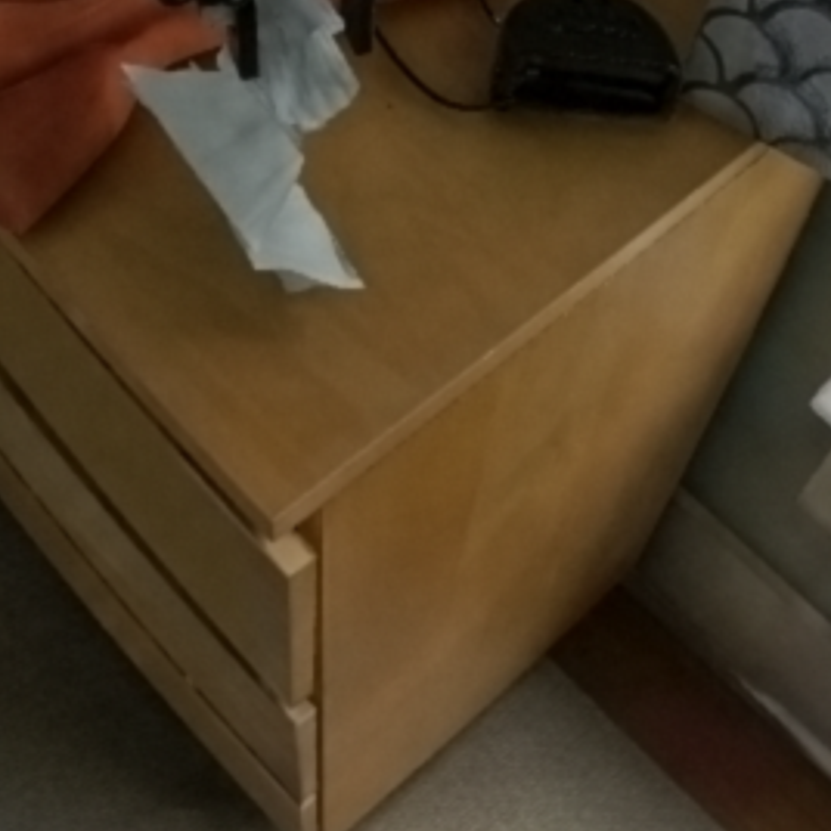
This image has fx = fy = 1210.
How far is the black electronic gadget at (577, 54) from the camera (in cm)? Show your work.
Actual size ≈ 9.6 cm
Endpoints: (493, 47), (681, 63)
Size in pixels = sqrt((681 - 493)^2 + (63 - 47)^2) = 189 px
Distance from the camera = focal length * actual size / size in pixels = 1210 * 9.6 / 189 = 61.5 cm
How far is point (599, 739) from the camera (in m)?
1.20
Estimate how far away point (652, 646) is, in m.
1.27
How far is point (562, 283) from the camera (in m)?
0.56
